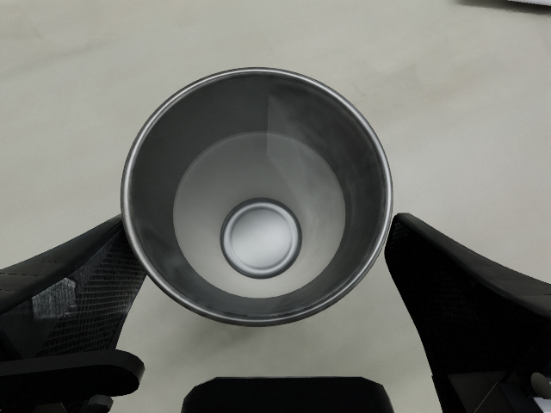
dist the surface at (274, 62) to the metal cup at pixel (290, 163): 6 inches
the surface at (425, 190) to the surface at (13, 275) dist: 10 inches
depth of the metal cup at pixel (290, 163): 5 inches
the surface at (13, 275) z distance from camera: 3 inches
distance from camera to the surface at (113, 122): 9 inches
